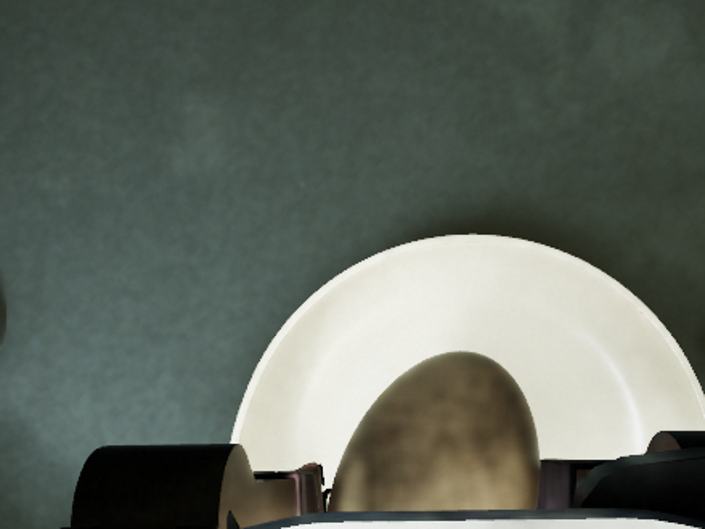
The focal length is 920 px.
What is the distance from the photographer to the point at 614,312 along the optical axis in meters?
0.23

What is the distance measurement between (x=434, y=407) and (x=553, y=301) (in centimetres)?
8.0

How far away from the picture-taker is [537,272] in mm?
237

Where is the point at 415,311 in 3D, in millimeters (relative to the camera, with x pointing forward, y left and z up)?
(247, -17, -13)

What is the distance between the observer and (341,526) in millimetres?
76

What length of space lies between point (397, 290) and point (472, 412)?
0.08 meters

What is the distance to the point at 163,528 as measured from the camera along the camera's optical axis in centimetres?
11.7

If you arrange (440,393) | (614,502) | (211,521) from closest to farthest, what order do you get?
(614,502), (211,521), (440,393)

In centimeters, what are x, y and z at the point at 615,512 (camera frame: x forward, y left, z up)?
(7.7, -2.2, -2.1)

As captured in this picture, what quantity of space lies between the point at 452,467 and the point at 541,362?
0.08 meters

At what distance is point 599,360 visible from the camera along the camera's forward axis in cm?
24.1

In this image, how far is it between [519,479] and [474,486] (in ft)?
0.03

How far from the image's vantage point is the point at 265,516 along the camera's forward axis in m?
0.14

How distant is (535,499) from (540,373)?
70 millimetres

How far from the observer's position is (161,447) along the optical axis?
0.12 m

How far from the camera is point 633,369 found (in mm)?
238

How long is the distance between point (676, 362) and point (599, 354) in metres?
0.03

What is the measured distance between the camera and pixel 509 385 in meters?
0.18

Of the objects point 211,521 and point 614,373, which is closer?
point 211,521

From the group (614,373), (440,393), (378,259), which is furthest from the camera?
(614,373)

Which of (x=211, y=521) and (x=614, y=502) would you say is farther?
(x=211, y=521)

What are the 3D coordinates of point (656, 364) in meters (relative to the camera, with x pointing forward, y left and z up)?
(0.231, -0.077, -0.025)

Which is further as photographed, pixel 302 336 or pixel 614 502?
pixel 302 336
